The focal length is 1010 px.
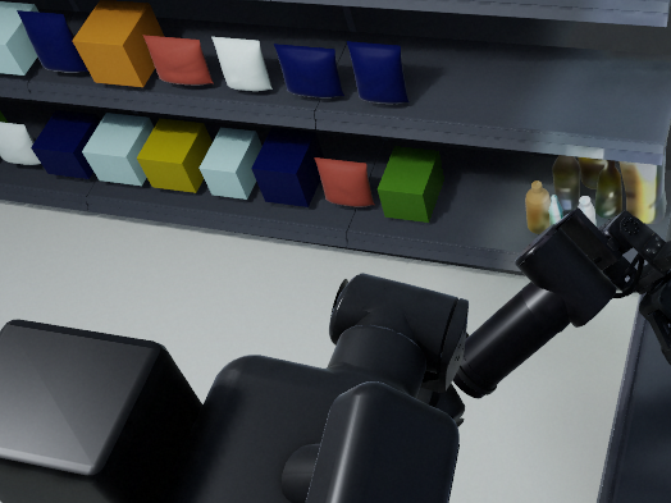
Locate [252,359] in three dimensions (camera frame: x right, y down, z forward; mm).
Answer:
(-83, 109, 1031)

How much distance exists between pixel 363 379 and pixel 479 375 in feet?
1.250

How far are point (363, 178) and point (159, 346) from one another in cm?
198.7

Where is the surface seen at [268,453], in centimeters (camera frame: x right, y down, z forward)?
(-6.4, 19.0, 95.5)

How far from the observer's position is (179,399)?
100.4cm

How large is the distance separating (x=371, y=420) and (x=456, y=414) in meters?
0.521

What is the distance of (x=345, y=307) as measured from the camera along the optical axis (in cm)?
108.1

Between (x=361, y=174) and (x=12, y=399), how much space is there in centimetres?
201.5

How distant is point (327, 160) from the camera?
2941 millimetres

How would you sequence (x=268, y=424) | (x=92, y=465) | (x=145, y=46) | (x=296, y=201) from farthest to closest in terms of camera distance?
(x=296, y=201), (x=145, y=46), (x=268, y=424), (x=92, y=465)

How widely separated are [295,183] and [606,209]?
0.893m

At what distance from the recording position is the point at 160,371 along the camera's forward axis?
0.965 meters

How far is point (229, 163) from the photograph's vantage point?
10.067 feet

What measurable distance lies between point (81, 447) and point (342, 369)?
0.860ft

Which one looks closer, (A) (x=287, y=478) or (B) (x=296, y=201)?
(A) (x=287, y=478)

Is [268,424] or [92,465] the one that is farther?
[268,424]

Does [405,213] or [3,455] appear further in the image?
[405,213]

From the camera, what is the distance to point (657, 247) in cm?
128.1

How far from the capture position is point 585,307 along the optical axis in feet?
4.154

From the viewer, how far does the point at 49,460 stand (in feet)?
3.001

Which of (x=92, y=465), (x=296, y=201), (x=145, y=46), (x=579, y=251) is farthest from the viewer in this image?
(x=296, y=201)

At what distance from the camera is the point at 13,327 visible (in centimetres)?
102.1

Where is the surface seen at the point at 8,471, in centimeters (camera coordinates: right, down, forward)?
(-29.6, 20.1, 94.5)
